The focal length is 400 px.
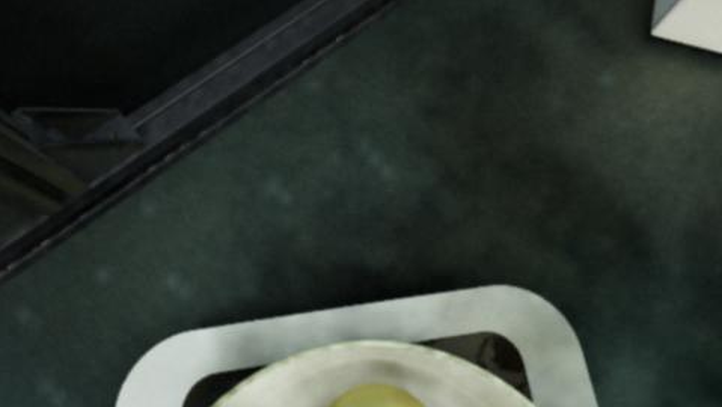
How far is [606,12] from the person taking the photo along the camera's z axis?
23.0cm

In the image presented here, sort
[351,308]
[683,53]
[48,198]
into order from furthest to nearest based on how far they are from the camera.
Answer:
[683,53] → [48,198] → [351,308]

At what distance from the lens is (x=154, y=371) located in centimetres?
12.7

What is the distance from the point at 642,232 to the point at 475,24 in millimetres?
133

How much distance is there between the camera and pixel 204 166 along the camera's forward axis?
0.19m

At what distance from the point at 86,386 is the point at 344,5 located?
0.20 meters

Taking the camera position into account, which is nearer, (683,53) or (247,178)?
(247,178)

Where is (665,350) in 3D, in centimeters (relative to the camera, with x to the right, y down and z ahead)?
(12.9, 6.3, 16.4)

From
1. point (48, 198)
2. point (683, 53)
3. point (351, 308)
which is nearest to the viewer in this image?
point (351, 308)

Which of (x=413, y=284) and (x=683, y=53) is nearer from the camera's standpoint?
(x=413, y=284)

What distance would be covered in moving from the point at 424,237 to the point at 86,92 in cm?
15.3

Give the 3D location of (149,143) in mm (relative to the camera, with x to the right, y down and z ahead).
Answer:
(-90, -24, 177)

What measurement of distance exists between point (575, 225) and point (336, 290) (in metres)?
0.11

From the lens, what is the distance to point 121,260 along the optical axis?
6.94 inches

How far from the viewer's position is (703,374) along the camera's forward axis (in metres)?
0.16

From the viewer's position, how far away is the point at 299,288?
0.17m

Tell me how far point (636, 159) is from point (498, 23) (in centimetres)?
9.9

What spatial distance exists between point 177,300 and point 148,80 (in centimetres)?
10.0

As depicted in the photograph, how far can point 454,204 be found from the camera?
0.19 meters

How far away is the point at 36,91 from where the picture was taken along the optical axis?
0.15 metres

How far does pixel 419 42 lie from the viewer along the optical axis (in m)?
0.22

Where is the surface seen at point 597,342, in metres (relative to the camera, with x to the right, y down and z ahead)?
(0.100, 0.060, 0.165)

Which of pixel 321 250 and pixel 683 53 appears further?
pixel 683 53
